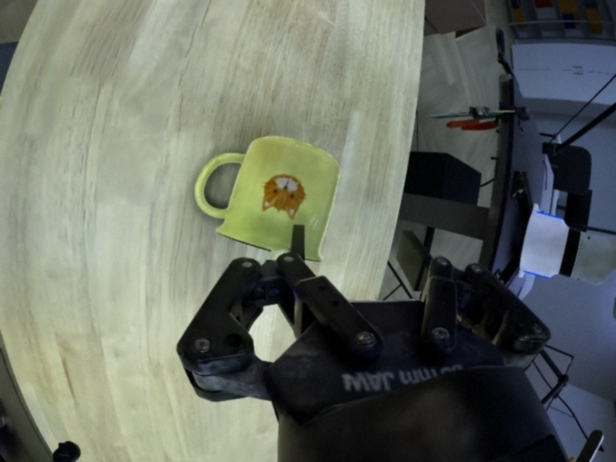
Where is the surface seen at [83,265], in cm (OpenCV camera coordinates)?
(-19.9, 3.0, 18.4)

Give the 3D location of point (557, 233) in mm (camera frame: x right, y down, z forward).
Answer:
(559, 4, 431)

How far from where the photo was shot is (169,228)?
0.227 m

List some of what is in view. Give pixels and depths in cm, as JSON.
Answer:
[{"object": "mug", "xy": [261, 202], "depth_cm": 19.4}]

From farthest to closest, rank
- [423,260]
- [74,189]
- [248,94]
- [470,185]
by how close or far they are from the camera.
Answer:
[470,185]
[248,94]
[74,189]
[423,260]

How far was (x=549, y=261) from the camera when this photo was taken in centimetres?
44.3

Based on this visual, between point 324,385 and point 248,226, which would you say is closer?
point 324,385

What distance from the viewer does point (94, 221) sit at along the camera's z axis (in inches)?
7.27

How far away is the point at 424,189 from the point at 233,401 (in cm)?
118.6

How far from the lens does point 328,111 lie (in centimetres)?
29.6

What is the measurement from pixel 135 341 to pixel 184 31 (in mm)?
303

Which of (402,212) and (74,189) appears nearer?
(74,189)

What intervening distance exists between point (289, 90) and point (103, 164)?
0.196 meters

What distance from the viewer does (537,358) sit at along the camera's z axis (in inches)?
30.88

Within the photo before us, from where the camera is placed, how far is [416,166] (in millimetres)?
1239

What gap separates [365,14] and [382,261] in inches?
14.63

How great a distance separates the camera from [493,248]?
47.2 centimetres

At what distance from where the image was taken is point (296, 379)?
0.223 feet
